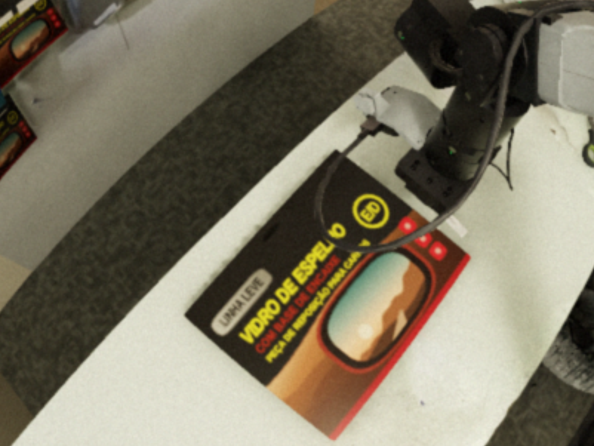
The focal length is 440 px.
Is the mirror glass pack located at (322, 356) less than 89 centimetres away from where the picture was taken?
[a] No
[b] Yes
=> b
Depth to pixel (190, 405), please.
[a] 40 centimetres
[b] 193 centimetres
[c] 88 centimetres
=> a
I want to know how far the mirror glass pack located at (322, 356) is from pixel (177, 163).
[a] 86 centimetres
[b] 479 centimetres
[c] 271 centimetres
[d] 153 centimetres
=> d
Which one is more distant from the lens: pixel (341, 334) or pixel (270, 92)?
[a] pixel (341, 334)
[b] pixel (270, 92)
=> b
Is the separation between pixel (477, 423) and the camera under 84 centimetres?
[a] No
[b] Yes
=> b
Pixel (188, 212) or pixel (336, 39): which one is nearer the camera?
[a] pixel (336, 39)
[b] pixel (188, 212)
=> b
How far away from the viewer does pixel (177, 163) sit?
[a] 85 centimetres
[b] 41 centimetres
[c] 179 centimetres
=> c
